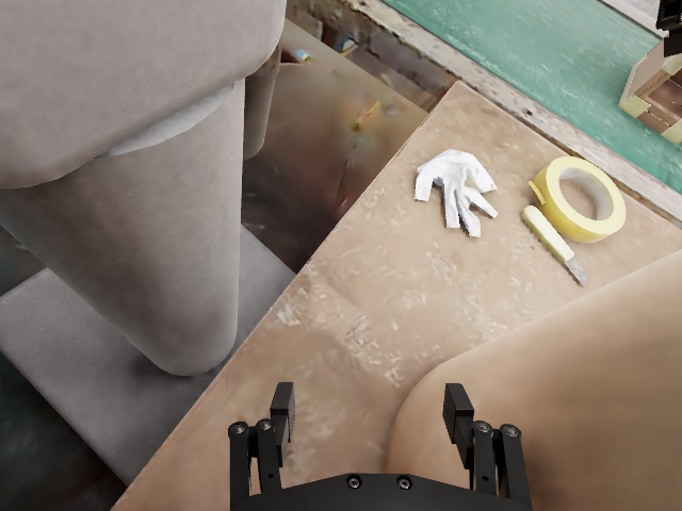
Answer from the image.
> how far is it the utility knife at <564, 249> to the white glove at <467, 184>
Options: 13.4 centimeters | 7.5 centimeters | 4.2 centimeters
13.4 centimeters
> As seen in the photo, which lies farther from the camera: point <96, 65> or the utility knife at <564, 249>?
Options: point <96, 65> | the utility knife at <564, 249>
the utility knife at <564, 249>
> What's the camera depth reading for the white glove at <467, 184>?
Options: 65.5 centimeters | 99.0 centimeters | 43.3 centimeters
43.3 centimeters
> what is distance between point <297, 508> and point <679, 95>
Options: 54.9 centimeters | 83.4 centimeters | 126.8 centimeters
83.4 centimeters
